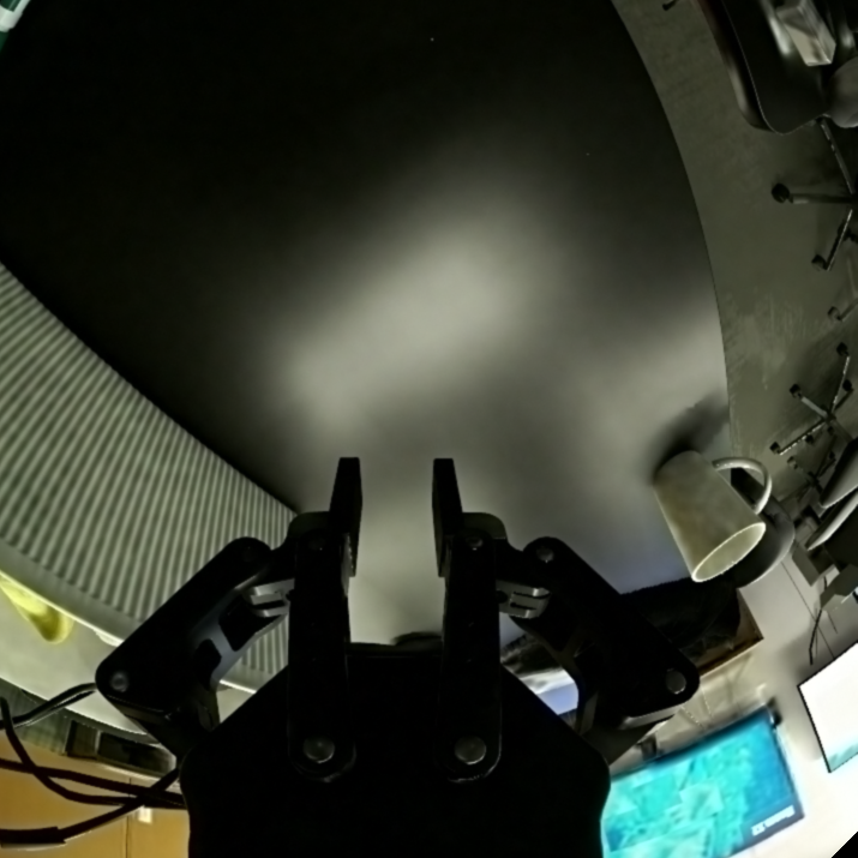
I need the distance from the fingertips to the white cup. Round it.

12 inches

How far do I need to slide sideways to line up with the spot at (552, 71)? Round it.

Right: 3 inches

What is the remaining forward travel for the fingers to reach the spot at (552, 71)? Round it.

4 inches

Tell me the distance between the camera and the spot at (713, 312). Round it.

10 inches

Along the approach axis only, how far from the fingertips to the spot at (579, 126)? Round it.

4 inches

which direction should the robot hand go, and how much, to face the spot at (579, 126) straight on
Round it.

Right: 4 inches, up: 6 inches

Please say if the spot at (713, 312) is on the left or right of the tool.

Right

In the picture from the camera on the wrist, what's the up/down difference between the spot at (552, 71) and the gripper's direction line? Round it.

Up: 7 inches

